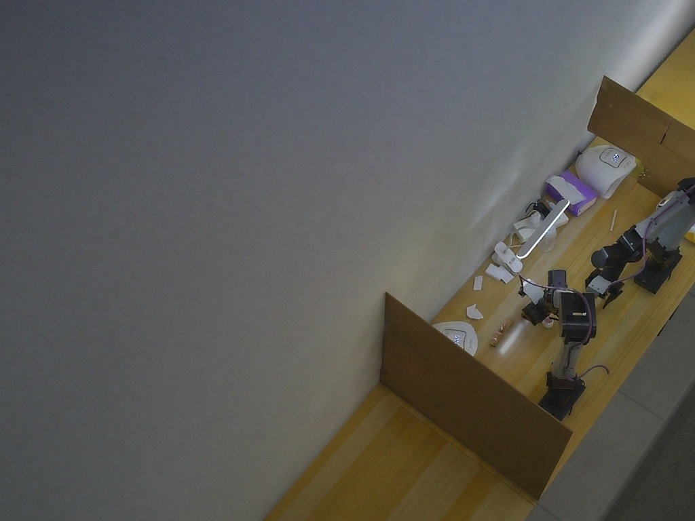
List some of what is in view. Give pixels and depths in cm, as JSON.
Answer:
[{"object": "purple tissue pack", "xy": [565, 182], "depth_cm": 286.4}, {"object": "white nail lamp", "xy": [605, 175], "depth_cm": 285.1}, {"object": "white desk lamp", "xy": [513, 263], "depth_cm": 272.9}, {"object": "brown cardboard sheet", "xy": [502, 420], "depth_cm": 213.8}]

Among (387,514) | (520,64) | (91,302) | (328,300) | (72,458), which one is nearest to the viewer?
(91,302)

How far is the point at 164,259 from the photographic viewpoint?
126.0 cm

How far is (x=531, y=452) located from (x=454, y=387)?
27.0 centimetres

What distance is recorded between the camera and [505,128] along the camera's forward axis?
7.324 feet

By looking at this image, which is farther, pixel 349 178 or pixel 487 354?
pixel 487 354

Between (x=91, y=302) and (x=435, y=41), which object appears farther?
(x=435, y=41)

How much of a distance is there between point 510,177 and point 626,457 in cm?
133.3

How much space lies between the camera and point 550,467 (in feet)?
6.939

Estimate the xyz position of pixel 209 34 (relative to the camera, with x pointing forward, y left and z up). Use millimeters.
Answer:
(1070, 186, 305)

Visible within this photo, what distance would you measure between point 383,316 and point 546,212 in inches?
34.51

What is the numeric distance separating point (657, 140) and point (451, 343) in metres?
1.226

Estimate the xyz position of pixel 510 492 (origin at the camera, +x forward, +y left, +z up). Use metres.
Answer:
(2.332, -0.480, -0.682)

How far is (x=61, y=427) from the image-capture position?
4.193 feet

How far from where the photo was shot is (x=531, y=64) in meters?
2.126

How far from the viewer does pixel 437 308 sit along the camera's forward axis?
2638 millimetres

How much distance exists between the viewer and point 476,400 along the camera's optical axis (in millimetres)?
2175

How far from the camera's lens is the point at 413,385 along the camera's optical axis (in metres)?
2.404
